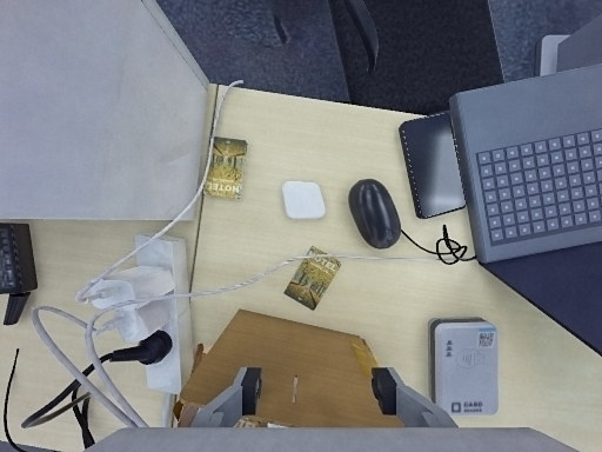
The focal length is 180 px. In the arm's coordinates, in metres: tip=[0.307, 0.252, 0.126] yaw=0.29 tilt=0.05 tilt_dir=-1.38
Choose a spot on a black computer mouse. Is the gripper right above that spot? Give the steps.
Black computer mouse: at (375, 217)
Spot straight below the gripper: (308, 294)
Gap right in the picture: about 0.087 m
Gap up in the picture: about 0.116 m
Picture right, in the arm's axes = (cos(yaw), sin(yaw)) = (cos(0.29), sin(0.29)) = (0.958, 0.286)
Picture up, in the arm's axes = (-sin(yaw), cos(yaw)) = (-0.286, 0.958)
Move = gap right * picture right + gap up * picture up = 0.087 * (0.958, 0.286) + 0.116 * (-0.286, 0.958) = (0.050, 0.136) m
Goal = tip + move = (0.307, 0.252) + (0.050, 0.136) = (0.357, 0.388) m
Distance to move = sqrt(0.050^2 + 0.136^2) = 0.145 m
Lined up (within 0.02 m)? 0.145 >= 0.02, so no
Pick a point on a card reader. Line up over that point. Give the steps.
Card reader: at (463, 383)
Spot straight below the gripper: (308, 294)
Gap right in the picture: about 0.216 m
Gap up in the picture: about -0.116 m
Picture right, in the arm's axes = (cos(yaw), sin(yaw)) = (cos(0.29), sin(0.29)) = (0.958, 0.286)
Picture up, in the arm's axes = (-sin(yaw), cos(yaw)) = (-0.286, 0.958)
Move = gap right * picture right + gap up * picture up = 0.216 * (0.958, 0.286) + (-0.116) * (-0.286, 0.958) = (0.240, -0.049) m
Goal = tip + move = (0.307, 0.252) + (0.240, -0.049) = (0.547, 0.203) m
Distance to move = sqrt(0.240^2 + (-0.049)^2) = 0.245 m
Lined up before moving (within 0.02 m)? 0.245 >= 0.02, so no
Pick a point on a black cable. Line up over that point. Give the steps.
Black cable: at (38, 421)
Spot straight below the gripper: (308, 294)
Gap right in the picture: about -0.285 m
Gap up in the picture: about -0.097 m
Picture right, in the arm's axes = (cos(yaw), sin(yaw)) = (cos(0.29), sin(0.29)) = (0.958, 0.286)
Picture up, in the arm's axes = (-sin(yaw), cos(yaw)) = (-0.286, 0.958)
Move = gap right * picture right + gap up * picture up = -0.285 * (0.958, 0.286) + (-0.097) * (-0.286, 0.958) = (-0.245, -0.174) m
Goal = tip + move = (0.307, 0.252) + (-0.245, -0.174) = (0.062, 0.078) m
Distance to move = sqrt((-0.245)^2 + (-0.174)^2) = 0.301 m
Lined up before moving (within 0.02 m)? 0.301 >= 0.02, so no
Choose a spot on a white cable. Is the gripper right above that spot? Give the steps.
White cable: at (81, 378)
Spot straight below the gripper: (308, 294)
Gap right in the picture: about -0.187 m
Gap up in the picture: about -0.015 m
Picture right, in the arm's axes = (cos(yaw), sin(yaw)) = (cos(0.29), sin(0.29)) = (0.958, 0.286)
Picture up, in the arm's axes = (-sin(yaw), cos(yaw)) = (-0.286, 0.958)
Move = gap right * picture right + gap up * picture up = -0.187 * (0.958, 0.286) + (-0.015) * (-0.286, 0.958) = (-0.175, -0.068) m
Goal = tip + move = (0.307, 0.252) + (-0.175, -0.068) = (0.132, 0.184) m
Distance to move = sqrt((-0.175)^2 + (-0.068)^2) = 0.188 m
Lined up (within 0.02 m)? 0.188 >= 0.02, so no
